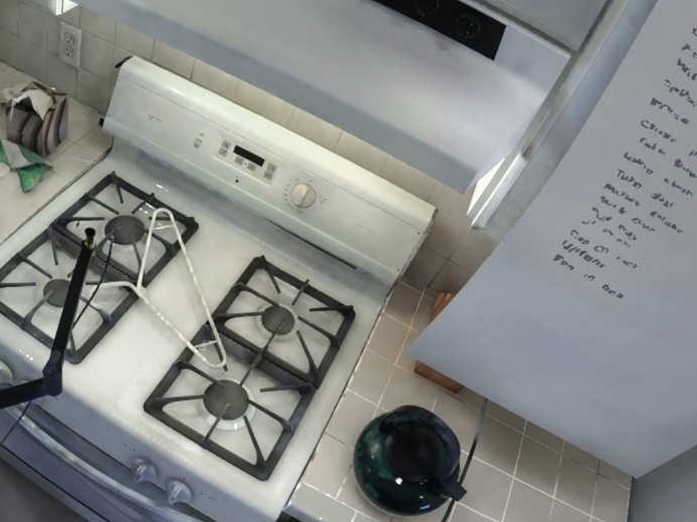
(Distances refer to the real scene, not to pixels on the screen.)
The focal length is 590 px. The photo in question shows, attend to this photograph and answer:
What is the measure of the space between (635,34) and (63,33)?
126.3cm

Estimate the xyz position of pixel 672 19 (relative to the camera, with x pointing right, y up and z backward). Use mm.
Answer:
(374, 259, -559)

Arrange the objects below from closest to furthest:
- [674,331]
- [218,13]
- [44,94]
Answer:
[218,13] < [674,331] < [44,94]

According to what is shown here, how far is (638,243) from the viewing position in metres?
0.749

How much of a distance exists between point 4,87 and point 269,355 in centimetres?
101.6

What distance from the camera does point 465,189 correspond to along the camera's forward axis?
2.090 feet

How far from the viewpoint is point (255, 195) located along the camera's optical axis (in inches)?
47.54

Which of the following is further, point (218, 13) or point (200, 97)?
point (200, 97)

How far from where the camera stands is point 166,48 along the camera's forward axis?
3.937ft

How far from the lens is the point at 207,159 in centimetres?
119.8

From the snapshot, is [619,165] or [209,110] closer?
[619,165]

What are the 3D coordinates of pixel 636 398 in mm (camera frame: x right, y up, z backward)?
(492, -233, -906)

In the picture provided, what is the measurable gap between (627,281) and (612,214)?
11.4 centimetres

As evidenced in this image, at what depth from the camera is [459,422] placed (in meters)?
1.189

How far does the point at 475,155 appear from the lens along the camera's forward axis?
62.4cm

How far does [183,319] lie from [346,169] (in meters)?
0.442

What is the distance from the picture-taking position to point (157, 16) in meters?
0.620
